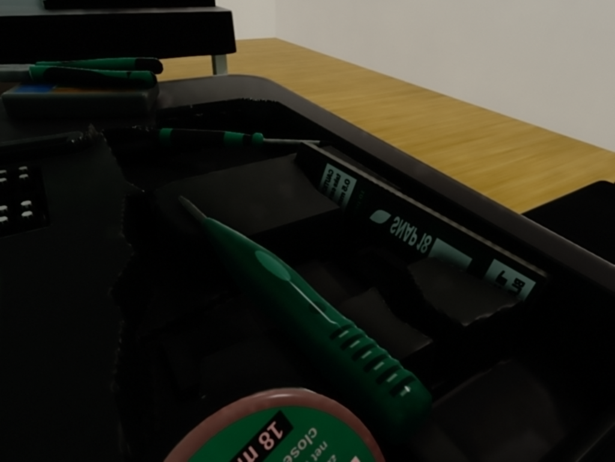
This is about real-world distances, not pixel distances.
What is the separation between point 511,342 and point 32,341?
0.150 meters

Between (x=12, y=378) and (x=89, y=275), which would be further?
(x=89, y=275)

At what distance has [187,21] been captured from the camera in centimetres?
107.0

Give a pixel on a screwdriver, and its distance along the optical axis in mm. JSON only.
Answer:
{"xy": [210, 136], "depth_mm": 242}

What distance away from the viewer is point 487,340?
0.421 ft

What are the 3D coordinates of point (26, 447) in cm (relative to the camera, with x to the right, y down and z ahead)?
(-6.0, 4.7, 8.5)

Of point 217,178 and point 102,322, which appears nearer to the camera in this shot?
point 102,322

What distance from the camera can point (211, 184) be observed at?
18.5cm

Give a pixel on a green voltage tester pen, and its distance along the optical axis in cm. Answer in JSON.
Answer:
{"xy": [386, 390], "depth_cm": 8.7}

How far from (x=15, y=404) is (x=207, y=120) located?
0.214 meters

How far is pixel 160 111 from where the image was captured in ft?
0.842

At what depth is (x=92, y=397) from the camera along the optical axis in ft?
0.312

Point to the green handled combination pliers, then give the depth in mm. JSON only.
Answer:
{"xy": [84, 76], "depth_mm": 338}

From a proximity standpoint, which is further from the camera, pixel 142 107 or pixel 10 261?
pixel 142 107

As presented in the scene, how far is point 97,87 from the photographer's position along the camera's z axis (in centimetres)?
34.4

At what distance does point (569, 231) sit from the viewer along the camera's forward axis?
0.701m

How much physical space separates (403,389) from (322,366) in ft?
0.069

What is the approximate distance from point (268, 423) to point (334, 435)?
0.55 inches

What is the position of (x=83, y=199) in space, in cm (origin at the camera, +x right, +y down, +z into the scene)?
(-9.7, -1.4, 17.0)

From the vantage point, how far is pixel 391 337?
114 mm
